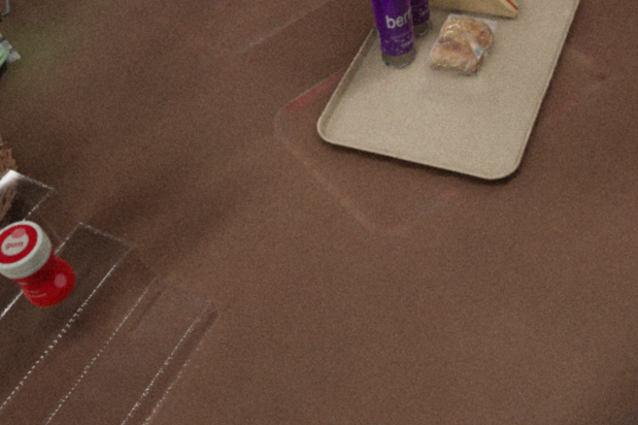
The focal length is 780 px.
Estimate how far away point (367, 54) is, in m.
1.096
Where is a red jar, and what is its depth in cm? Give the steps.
Pixel: (25, 238)
Endpoints: (1, 231), (66, 296)
Size in pixels = sqrt((66 - 1)**2 + (296 - 231)**2) = 92 px
Real size ~ 9.3 cm
Distance from the camera = focal length * real size / size in pixels = 780 * 9.3 / 92 = 78.8 cm
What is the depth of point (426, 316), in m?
0.830
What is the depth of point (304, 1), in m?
1.200
